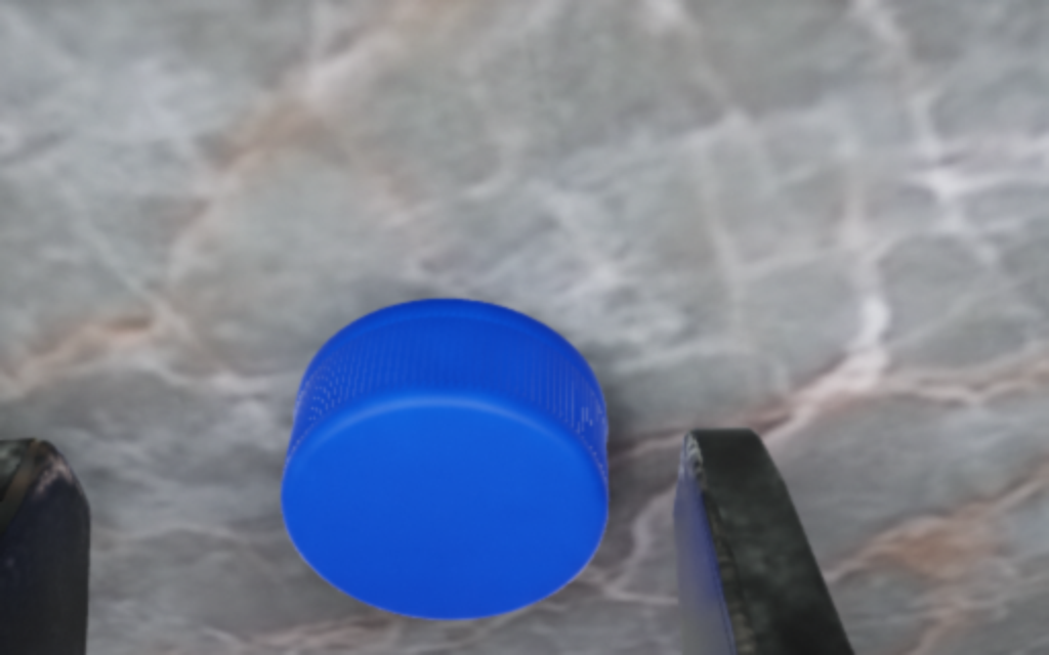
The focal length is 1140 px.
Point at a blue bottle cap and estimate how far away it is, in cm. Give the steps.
Pixel: (480, 506)
Edges: (285, 459), (605, 459)
Size in pixels = 605 − 285 = 320 px
Actual size ≈ 2.8 cm
Depth = focal length × actual size ÷ size in pixels = 1140 × 2.8 ÷ 320 = 10.0 cm
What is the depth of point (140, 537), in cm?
12.2
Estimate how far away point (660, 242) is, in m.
0.099
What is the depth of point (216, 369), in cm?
10.8
